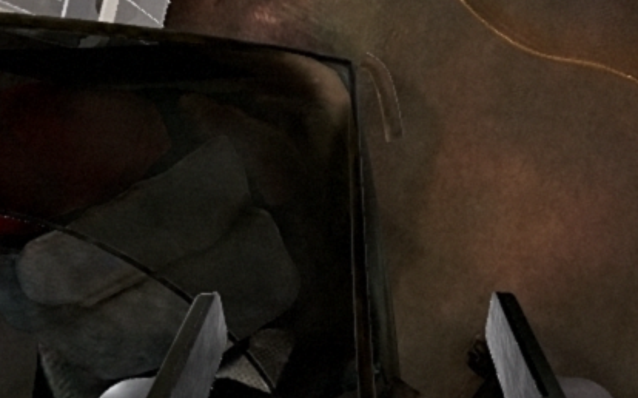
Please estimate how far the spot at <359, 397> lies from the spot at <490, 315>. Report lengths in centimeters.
4.8 centimeters.
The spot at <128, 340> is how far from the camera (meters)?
0.343 meters.
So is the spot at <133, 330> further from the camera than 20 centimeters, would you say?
Yes.
